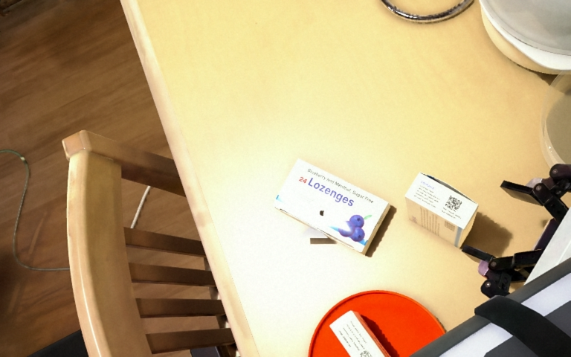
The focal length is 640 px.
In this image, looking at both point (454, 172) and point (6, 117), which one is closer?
point (454, 172)

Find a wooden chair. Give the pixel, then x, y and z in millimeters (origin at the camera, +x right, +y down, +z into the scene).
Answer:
(109, 280), at (-202, 116, 735)

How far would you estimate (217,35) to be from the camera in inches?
33.76

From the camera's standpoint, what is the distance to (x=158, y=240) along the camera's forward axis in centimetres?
86.6

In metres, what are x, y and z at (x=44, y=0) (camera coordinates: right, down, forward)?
(-0.724, -0.535, 1.924)

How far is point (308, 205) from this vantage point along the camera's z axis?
0.741 meters

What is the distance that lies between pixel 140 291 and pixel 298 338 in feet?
3.210

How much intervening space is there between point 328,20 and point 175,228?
3.120ft

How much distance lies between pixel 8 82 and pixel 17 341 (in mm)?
745

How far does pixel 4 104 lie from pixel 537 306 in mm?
1869

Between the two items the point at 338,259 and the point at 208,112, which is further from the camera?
the point at 208,112

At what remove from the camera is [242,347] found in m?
0.754

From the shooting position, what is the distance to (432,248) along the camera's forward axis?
72.7 centimetres

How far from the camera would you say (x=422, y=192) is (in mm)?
624

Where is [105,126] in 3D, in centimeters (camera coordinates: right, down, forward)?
(-49.6, -14.3, 177.0)

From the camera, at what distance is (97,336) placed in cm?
68.0

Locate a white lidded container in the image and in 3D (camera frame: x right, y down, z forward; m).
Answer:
(502, 42), at (0.242, -0.153, 0.717)

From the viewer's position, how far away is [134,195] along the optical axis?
169.9cm

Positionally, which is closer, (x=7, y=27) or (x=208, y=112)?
(x=208, y=112)

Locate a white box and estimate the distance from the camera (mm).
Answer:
(442, 208), 616 mm
